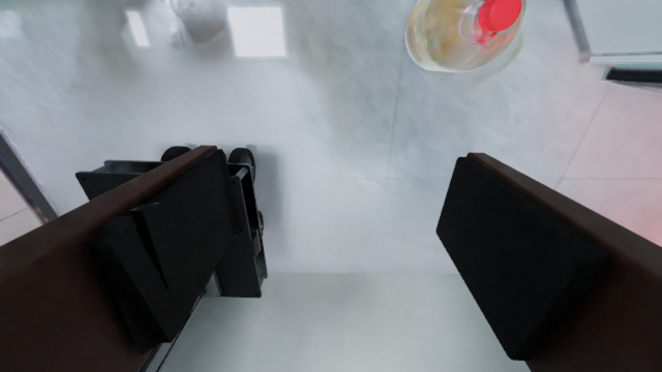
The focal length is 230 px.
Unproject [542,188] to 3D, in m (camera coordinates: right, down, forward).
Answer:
(0.039, 0.000, 0.042)

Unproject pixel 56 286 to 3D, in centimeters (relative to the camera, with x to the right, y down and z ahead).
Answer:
(-3.2, 1.2, 2.6)

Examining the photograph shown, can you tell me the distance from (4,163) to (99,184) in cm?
80.0

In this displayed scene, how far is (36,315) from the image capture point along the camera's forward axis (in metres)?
0.03

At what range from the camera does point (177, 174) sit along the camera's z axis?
46 millimetres

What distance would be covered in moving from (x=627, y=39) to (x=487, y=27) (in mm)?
473

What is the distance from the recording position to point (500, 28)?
49.8cm

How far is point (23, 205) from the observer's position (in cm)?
102.9

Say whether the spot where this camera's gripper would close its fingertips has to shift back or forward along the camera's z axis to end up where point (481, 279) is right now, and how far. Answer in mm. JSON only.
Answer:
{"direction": "back", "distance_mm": 18}

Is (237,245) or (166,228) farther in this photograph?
(237,245)

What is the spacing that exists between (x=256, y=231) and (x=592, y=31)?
1236mm

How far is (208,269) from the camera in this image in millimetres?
54

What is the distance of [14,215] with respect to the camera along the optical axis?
1003mm

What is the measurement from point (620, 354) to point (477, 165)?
0.04 m

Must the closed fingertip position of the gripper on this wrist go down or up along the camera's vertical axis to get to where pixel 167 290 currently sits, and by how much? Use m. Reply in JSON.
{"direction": "down", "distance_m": 0.016}

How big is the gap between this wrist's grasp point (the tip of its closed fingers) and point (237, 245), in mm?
783

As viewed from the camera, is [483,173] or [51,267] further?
[483,173]

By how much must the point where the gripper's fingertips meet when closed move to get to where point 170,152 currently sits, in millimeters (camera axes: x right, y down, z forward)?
(-613, -130, 796)

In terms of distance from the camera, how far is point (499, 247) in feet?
0.14

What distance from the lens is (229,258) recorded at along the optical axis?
30.93 inches

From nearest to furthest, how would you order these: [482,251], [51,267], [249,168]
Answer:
[51,267]
[482,251]
[249,168]

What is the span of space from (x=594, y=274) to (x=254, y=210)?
82.8 cm

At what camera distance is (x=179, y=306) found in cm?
4.4

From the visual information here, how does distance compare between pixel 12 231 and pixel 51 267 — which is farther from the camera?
pixel 12 231

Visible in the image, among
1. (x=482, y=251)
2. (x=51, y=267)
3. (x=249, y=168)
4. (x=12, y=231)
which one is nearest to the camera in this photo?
(x=51, y=267)

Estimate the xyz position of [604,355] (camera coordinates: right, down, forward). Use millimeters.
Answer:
(35, 22, 29)
